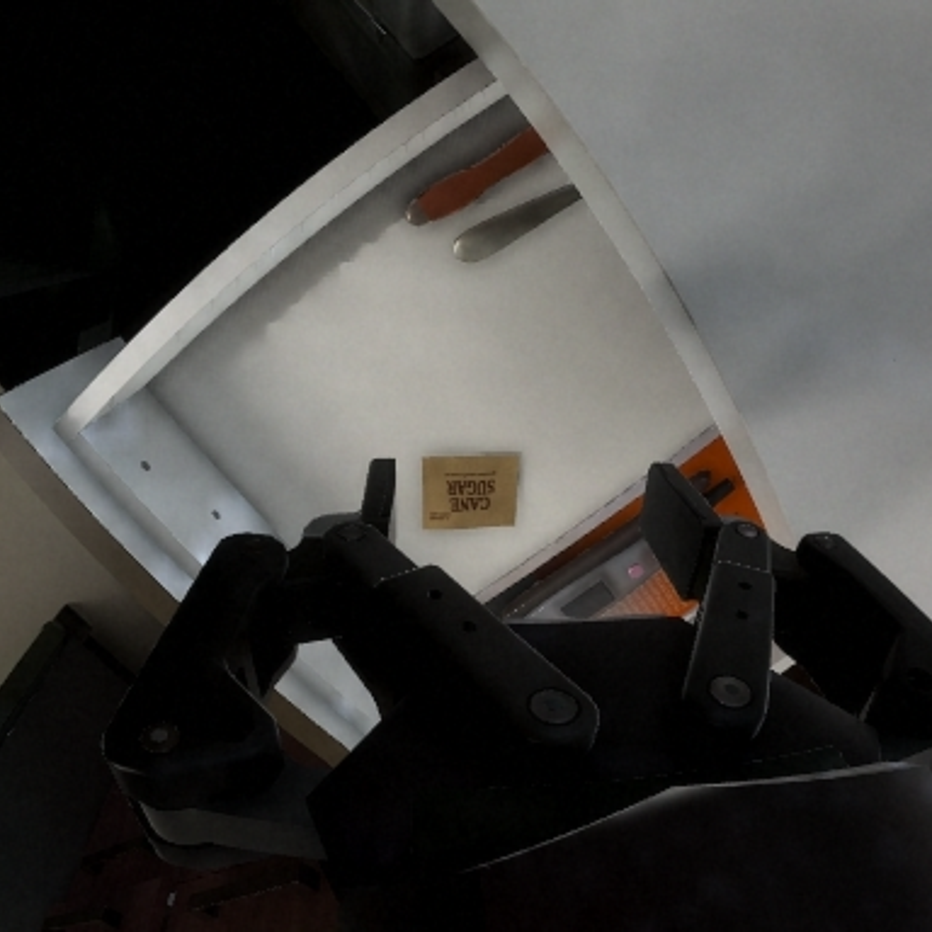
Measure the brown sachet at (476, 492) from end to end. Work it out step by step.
Actual size ≈ 6.0 cm
Endpoints: (422, 492), (516, 492)
Apparent size = 516 − 422 = 94 px
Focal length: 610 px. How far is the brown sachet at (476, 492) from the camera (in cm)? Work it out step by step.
Distance from the camera = focal length × actual size ÷ apparent size = 610 × 6.0 ÷ 94 = 38.9 cm
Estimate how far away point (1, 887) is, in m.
0.692
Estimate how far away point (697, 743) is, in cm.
7.0
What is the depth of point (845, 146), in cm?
16.6
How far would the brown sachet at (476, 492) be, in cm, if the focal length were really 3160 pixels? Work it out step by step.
Distance from the camera = focal length × actual size ÷ apparent size = 3160 × 6.0 ÷ 94 = 201.7 cm
